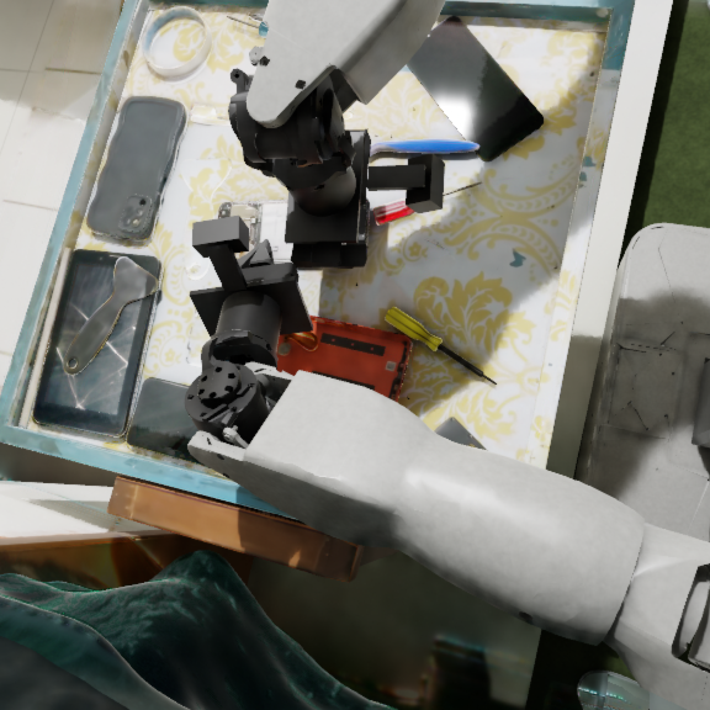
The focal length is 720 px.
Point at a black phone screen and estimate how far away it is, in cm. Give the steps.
Location: (465, 94)
Endpoints: (443, 112), (500, 66)
Apparent size = √((500 − 443)² + (112 − 66)²) = 73 px
Actual size ≈ 7.4 cm
Depth = focal length × actual size ÷ apparent size = 720 × 7.4 ÷ 73 = 73.0 cm
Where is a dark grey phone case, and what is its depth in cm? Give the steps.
Location: (150, 134)
Endpoints: (114, 237), (158, 97)
Apparent size = √((158 − 114)² + (237 − 97)²) = 147 px
Actual size ≈ 17.1 cm
Depth = focal length × actual size ÷ apparent size = 720 × 17.1 ÷ 147 = 83.8 cm
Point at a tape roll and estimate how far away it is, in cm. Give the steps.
Location: (150, 31)
Endpoints: (148, 61), (207, 22)
Apparent size = √((207 − 148)² + (61 − 22)²) = 71 px
Actual size ≈ 8.3 cm
Depth = focal length × actual size ÷ apparent size = 720 × 8.3 ÷ 71 = 84.2 cm
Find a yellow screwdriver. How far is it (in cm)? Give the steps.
Location: (423, 335)
Endpoints: (387, 311), (496, 384)
Apparent size = √((496 − 387)² + (384 − 311)²) = 131 px
Actual size ≈ 12.4 cm
Depth = focal length × actual size ÷ apparent size = 720 × 12.4 ÷ 131 = 68.2 cm
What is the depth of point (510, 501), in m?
0.48
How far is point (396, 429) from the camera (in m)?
0.53
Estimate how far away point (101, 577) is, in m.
0.74
